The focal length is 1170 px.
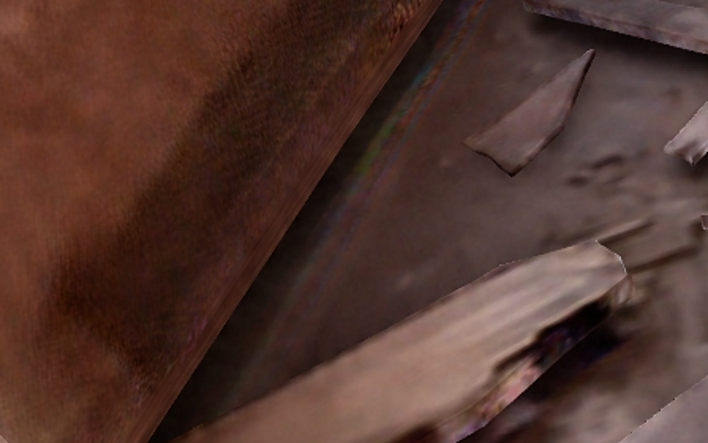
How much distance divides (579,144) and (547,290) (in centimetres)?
6.6

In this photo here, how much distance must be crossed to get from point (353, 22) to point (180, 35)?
58 mm

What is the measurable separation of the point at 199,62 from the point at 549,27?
5.20 inches

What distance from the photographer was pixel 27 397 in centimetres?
21.1

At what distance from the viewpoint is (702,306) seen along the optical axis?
0.249 m

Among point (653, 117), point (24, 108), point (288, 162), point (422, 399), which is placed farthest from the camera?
point (653, 117)

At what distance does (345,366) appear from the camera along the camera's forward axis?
0.830ft

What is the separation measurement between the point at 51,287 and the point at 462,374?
0.273 ft

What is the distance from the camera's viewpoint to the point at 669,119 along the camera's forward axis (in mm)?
296

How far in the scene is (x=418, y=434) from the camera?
23.2 centimetres

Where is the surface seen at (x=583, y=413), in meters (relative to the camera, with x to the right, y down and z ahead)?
(0.047, 0.040, 0.239)

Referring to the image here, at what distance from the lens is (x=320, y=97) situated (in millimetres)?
282

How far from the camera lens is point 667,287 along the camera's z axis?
0.256 meters

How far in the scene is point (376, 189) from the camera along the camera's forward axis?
12.54 inches

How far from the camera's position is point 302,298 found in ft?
0.973

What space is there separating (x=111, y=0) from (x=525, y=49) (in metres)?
0.146

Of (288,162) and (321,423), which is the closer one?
(321,423)

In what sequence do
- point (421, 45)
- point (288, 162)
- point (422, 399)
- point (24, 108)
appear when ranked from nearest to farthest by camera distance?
point (24, 108) → point (422, 399) → point (288, 162) → point (421, 45)

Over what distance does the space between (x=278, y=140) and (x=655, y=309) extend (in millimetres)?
92

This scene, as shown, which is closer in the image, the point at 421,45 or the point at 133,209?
the point at 133,209

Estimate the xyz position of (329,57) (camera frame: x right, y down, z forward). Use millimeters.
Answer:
(-6, -40, 285)

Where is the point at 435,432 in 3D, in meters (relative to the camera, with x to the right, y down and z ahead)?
(0.016, 0.042, 0.232)
